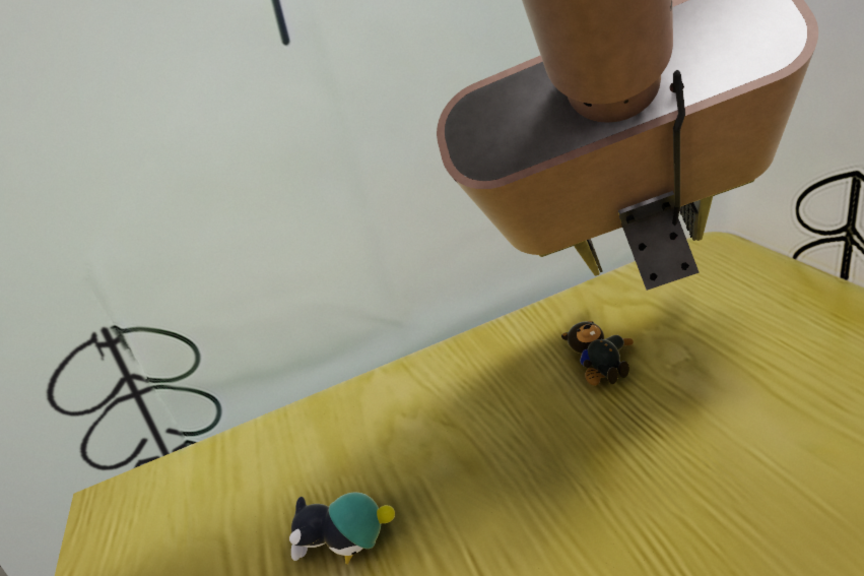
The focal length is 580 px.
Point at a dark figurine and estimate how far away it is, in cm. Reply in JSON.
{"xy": [583, 342], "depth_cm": 40.1}
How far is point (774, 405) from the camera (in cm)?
34.2
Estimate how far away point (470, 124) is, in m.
0.25
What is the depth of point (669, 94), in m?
0.22
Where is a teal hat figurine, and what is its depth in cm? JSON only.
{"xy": [315, 527], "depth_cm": 29.0}
